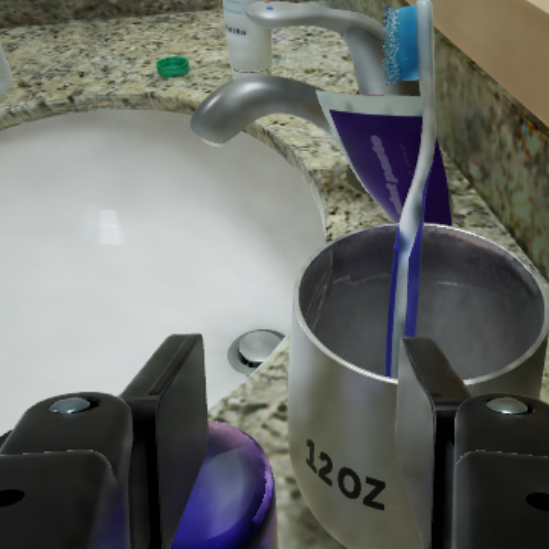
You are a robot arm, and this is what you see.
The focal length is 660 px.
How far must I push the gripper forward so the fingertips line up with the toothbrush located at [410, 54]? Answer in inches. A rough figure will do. 4 inches
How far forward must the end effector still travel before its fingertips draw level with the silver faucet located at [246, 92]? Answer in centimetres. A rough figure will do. 30 centimetres
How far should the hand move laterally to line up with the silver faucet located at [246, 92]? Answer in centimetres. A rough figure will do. 4 centimetres to the left
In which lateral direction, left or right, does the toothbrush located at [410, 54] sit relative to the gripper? Right
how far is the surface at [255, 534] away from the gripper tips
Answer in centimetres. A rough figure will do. 4 centimetres
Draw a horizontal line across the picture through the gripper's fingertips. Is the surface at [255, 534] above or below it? Below
